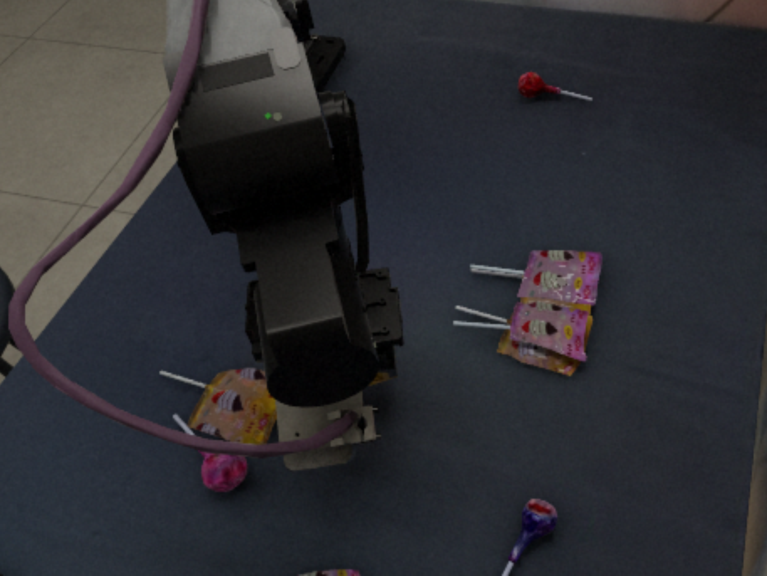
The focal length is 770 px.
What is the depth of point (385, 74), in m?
0.868
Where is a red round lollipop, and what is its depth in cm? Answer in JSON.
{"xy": [526, 81], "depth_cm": 80.1}
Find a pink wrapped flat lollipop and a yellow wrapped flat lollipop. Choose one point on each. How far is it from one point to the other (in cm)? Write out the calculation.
Pink wrapped flat lollipop: at (568, 326), depth ~ 60.8 cm
Yellow wrapped flat lollipop: at (516, 350), depth ~ 60.8 cm
Difference across the image ~ 4.5 cm
Depth difference = 60.8 - 60.8 = 0.0 cm
Straight-line distance = sqrt(difference across the image**2 + depth difference**2) = sqrt(4.5**2 + 0.0**2) = 4.5 cm
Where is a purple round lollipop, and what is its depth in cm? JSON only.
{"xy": [536, 528], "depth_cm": 50.3}
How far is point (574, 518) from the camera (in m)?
0.523
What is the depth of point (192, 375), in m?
0.622
